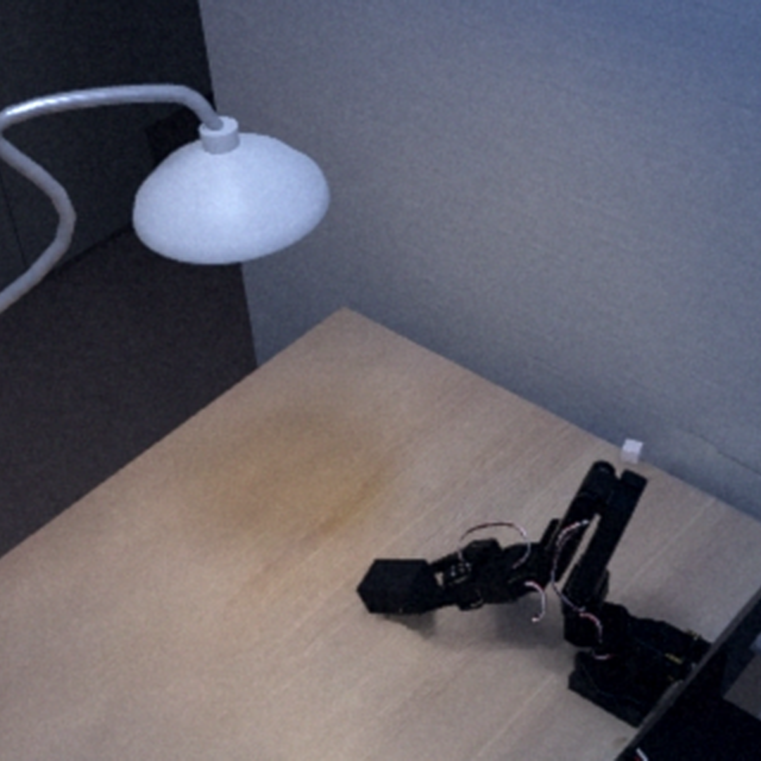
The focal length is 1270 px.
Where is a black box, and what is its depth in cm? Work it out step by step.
Position in the image: (405, 581)
Edges: (398, 559), (398, 615)
Apparent size = 615 - 559 = 56 px
Real size ≈ 6.1 cm
Depth = focal length · real size / apparent size = 1270 · 6.1 / 56 = 138.3 cm
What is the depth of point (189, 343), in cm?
304.3
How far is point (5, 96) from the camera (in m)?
2.96
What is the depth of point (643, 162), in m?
1.36
